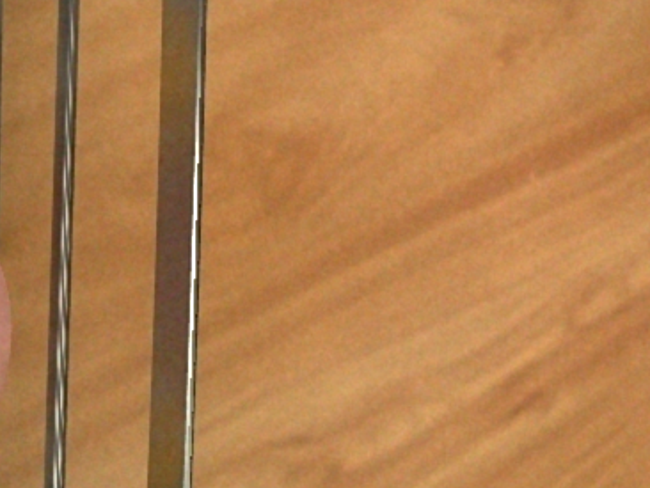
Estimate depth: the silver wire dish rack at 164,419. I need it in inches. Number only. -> 11.4
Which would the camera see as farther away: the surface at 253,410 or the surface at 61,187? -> surface at 253,410
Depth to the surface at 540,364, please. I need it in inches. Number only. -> 19.1
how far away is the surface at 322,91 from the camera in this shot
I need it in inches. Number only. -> 17.0
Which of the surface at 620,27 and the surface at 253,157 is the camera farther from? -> surface at 620,27
